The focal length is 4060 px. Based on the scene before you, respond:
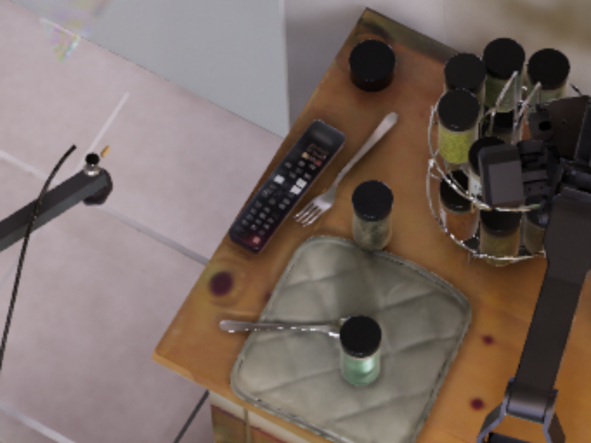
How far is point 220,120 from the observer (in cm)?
548.7

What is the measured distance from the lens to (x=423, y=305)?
439.2cm

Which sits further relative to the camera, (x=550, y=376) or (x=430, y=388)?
(x=430, y=388)

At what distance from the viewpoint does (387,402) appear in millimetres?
4344

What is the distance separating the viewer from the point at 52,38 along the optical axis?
218.22 inches

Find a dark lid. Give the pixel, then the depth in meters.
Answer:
(380, 70), 4.491 meters

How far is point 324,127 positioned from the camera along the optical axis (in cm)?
447.1

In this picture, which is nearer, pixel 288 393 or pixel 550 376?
pixel 550 376

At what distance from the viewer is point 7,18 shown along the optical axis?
5557mm

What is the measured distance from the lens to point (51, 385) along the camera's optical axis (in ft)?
17.474

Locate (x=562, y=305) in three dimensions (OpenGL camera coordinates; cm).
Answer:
(26.0, -8.2, -395.4)

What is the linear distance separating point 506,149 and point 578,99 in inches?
3.64

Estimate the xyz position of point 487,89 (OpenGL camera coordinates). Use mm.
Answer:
(204, 140, -4304)

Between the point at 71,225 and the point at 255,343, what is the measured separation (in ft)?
3.563

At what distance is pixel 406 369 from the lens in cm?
435.9

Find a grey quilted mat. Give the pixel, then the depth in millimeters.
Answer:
(428, 314), 4388 millimeters

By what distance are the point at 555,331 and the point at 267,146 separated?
1.561m

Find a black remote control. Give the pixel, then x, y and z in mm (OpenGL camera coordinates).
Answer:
(319, 154), at (27, 73, -4455)

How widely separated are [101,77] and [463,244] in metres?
1.242

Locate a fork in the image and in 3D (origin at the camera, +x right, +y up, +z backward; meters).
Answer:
(326, 203), at (0.034, 0.020, -4.450)

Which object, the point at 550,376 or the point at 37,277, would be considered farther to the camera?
the point at 37,277
